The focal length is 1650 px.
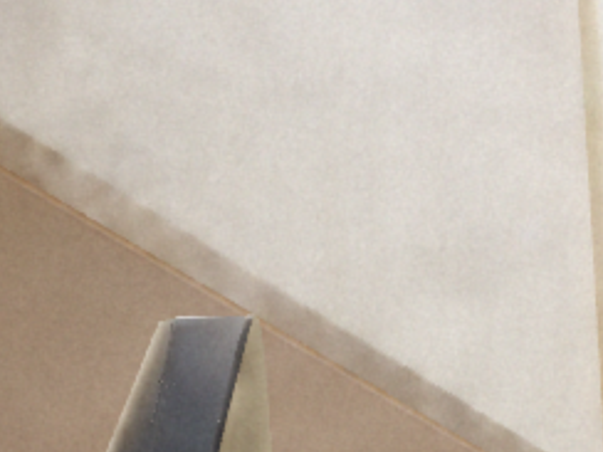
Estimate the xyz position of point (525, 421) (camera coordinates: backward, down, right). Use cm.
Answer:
(-42.8, 5.1, 5.9)

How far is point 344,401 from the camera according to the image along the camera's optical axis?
0.41 meters

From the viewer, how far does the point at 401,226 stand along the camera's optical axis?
0.42 meters

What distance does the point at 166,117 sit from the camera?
368mm

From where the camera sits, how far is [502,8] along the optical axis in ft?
1.67

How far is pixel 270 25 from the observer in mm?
411

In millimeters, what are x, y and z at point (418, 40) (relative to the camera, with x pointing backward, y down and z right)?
(-463, -52, 33)

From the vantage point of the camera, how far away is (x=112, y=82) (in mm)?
359

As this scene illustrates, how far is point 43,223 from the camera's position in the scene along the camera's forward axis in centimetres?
35.9

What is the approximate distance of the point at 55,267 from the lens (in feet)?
1.22

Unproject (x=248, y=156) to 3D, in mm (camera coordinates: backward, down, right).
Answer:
(-384, -16, -12)

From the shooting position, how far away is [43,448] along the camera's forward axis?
17.39 inches
